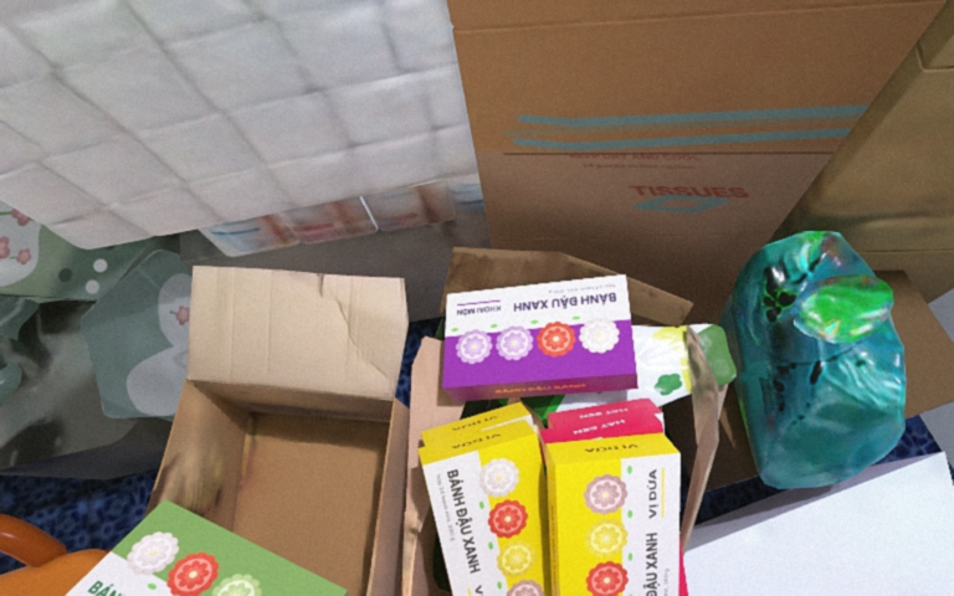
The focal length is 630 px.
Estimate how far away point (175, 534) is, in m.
0.650
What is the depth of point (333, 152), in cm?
71.3
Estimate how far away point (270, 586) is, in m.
0.611
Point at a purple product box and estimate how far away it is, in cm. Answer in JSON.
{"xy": [487, 323], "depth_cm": 80.6}
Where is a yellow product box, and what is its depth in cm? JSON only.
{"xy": [635, 474], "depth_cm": 66.3}
